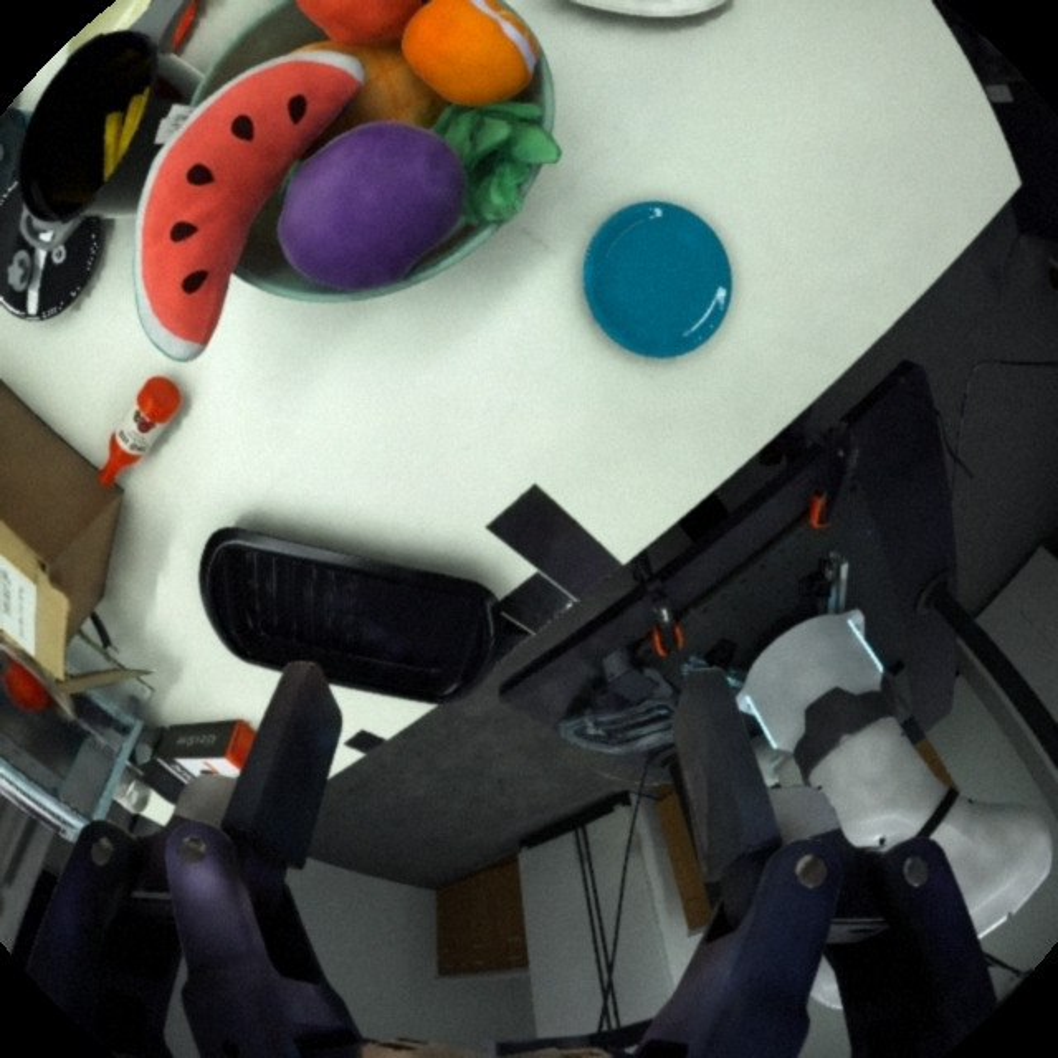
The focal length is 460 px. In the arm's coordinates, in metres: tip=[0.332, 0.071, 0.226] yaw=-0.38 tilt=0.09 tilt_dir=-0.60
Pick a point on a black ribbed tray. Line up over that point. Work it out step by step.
Black ribbed tray: pixel (428, 632)
Going straight down, the gripper lands at: (488, 387)
Gap right in the picture ≈ -0.061 m
Gap up in the picture ≈ -0.205 m
Picture right, in the arm's axes = (cos(yaw), sin(yaw)) = (cos(-0.38), sin(-0.38)) = (0.929, -0.371)
Picture up, in the arm's axes = (-sin(yaw), cos(yaw)) = (0.371, 0.929)
Move = gap right * picture right + gap up * picture up = -0.061 * (0.929, -0.371) + (-0.205) * (0.371, 0.929) = (-0.133, -0.168) m
Target = tip + move = (0.332, 0.071) + (-0.133, -0.168) = (0.199, -0.097) m
Distance to move = sqrt((-0.133)^2 + (-0.168)^2) = 0.214 m
Already lined up (within 0.02 m)? 0.214 >= 0.02, so no
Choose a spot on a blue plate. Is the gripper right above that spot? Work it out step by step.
Blue plate: pixel (648, 301)
Going straight down, the gripper lands at: (488, 387)
Gap right in the picture ≈ 0.099 m
Gap up in the picture ≈ 0.057 m
Picture right, in the arm's axes = (cos(yaw), sin(yaw)) = (cos(-0.38), sin(-0.38)) = (0.929, -0.371)
Picture up, in the arm's axes = (-sin(yaw), cos(yaw)) = (0.371, 0.929)
Move = gap right * picture right + gap up * picture up = 0.099 * (0.929, -0.371) + 0.057 * (0.371, 0.929) = (0.113, 0.016) m
Target = tip + move = (0.332, 0.071) + (0.113, 0.016) = (0.445, 0.087) m
Distance to move = sqrt(0.113^2 + 0.016^2) = 0.114 m
Lined up (within 0.02 m)? 0.114 >= 0.02, so no
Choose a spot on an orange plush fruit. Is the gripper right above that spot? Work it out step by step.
Orange plush fruit: pixel (462, 52)
Going straight down, the gripper lands at: (488, 387)
Gap right in the picture ≈ -0.007 m
Gap up in the picture ≈ 0.163 m
Picture right, in the arm's axes = (cos(yaw), sin(yaw)) = (cos(-0.38), sin(-0.38)) = (0.929, -0.371)
Picture up, in the arm's axes = (-sin(yaw), cos(yaw)) = (0.371, 0.929)
Move = gap right * picture right + gap up * picture up = -0.007 * (0.929, -0.371) + 0.163 * (0.371, 0.929) = (0.054, 0.154) m
Target = tip + move = (0.332, 0.071) + (0.054, 0.154) = (0.386, 0.225) m
Distance to move = sqrt(0.054^2 + 0.154^2) = 0.163 m
Lined up (within 0.02 m)? 0.163 >= 0.02, so no
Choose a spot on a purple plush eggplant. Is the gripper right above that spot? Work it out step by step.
Purple plush eggplant: pixel (329, 232)
Going straight down, the gripper lands at: (488, 387)
Gap right in the picture ≈ -0.053 m
Gap up in the picture ≈ 0.094 m
Picture right, in the arm's axes = (cos(yaw), sin(yaw)) = (cos(-0.38), sin(-0.38)) = (0.929, -0.371)
Picture up, in the arm's axes = (-sin(yaw), cos(yaw)) = (0.371, 0.929)
Move = gap right * picture right + gap up * picture up = -0.053 * (0.929, -0.371) + 0.094 * (0.371, 0.929) = (-0.014, 0.107) m
Target = tip + move = (0.332, 0.071) + (-0.014, 0.107) = (0.318, 0.178) m
Distance to move = sqrt((-0.014)^2 + 0.107^2) = 0.108 m
Lined up (within 0.02 m)? 0.108 >= 0.02, so no
